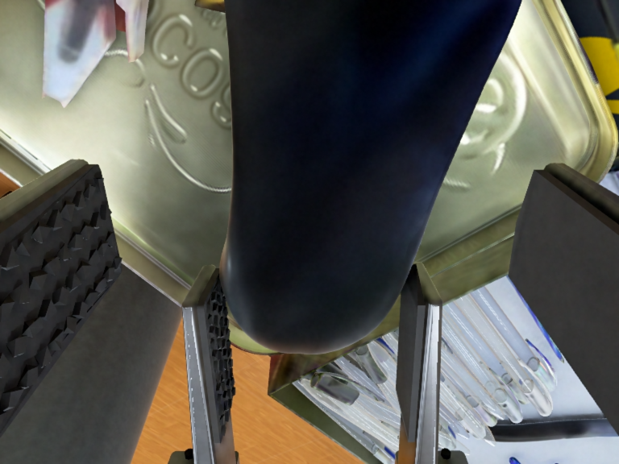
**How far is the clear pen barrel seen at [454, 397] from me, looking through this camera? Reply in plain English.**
About 27.2 centimetres from the camera.

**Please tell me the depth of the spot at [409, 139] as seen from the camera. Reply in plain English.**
Roughly 9.3 centimetres from the viewpoint.

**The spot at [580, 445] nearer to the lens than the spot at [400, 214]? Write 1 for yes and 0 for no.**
0

